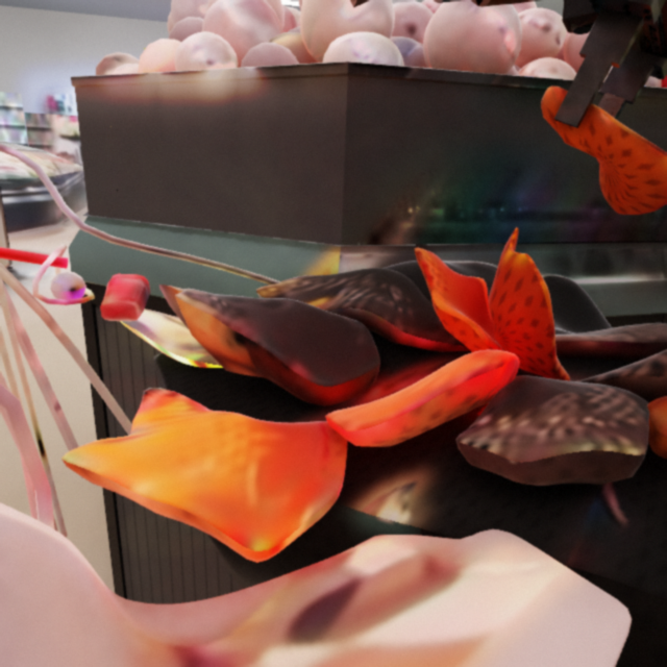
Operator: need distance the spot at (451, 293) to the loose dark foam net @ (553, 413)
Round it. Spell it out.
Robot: five inches
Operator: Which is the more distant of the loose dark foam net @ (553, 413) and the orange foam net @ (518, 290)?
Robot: the orange foam net
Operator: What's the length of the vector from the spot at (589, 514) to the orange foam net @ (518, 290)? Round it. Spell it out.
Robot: five inches
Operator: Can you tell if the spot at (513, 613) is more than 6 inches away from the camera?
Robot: yes
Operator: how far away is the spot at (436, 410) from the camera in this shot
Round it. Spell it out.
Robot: twelve inches
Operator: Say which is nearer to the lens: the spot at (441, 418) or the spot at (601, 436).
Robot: the spot at (601, 436)
